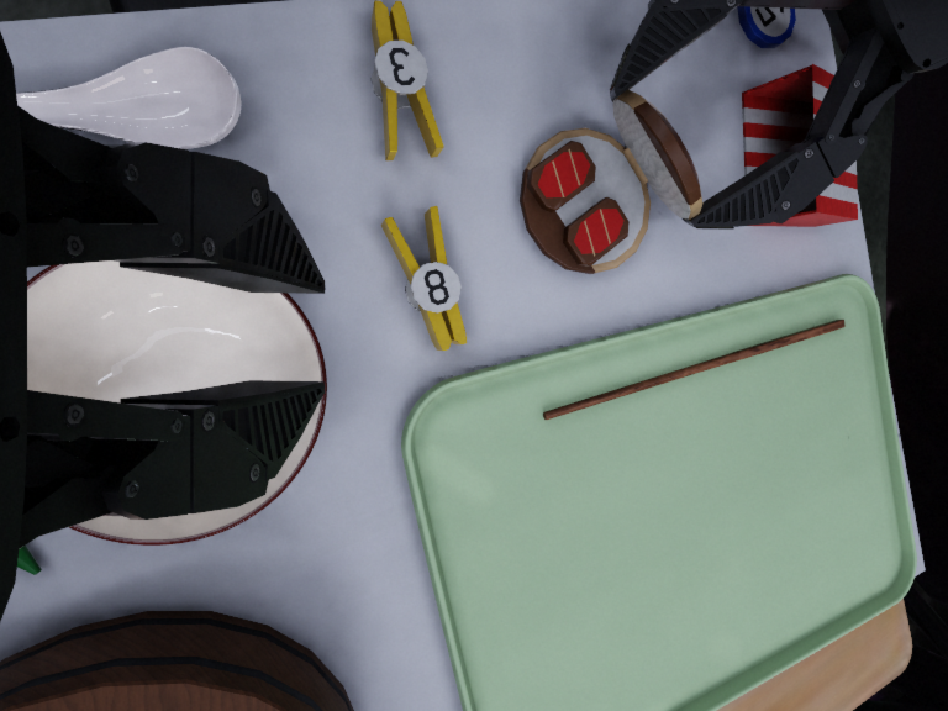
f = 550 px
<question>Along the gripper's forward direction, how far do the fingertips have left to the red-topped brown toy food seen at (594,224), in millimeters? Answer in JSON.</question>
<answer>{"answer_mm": 131}</answer>
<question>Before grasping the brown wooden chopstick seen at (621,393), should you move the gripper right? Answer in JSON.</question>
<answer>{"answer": true}</answer>
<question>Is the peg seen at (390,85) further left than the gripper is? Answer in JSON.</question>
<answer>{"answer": false}</answer>
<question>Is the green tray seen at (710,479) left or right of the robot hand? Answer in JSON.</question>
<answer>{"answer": "right"}</answer>
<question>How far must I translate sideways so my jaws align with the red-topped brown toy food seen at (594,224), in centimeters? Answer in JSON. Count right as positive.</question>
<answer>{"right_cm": 12.4}</answer>
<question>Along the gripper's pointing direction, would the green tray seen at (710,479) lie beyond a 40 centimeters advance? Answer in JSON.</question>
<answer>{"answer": false}</answer>
